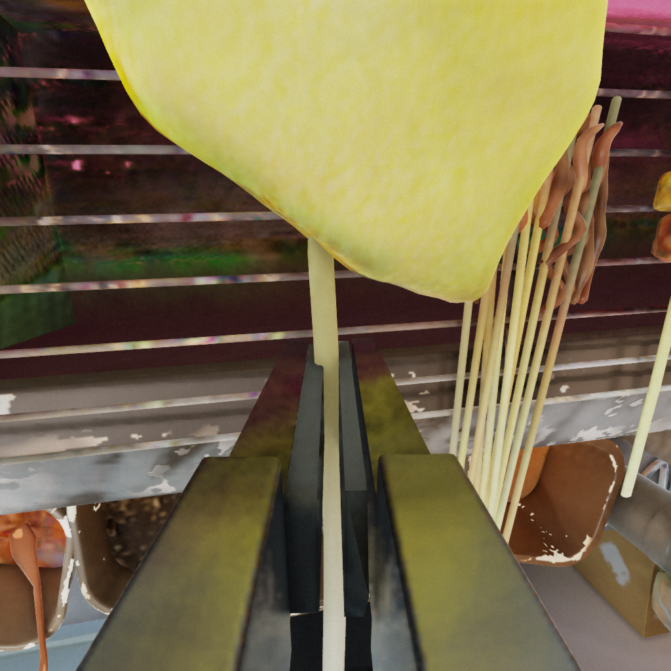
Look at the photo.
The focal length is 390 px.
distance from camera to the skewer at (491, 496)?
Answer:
0.163 m.
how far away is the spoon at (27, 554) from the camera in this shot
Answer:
0.332 m.
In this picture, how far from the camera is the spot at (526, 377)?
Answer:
0.179 m.
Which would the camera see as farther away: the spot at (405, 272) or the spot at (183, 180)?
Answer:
The spot at (183, 180).
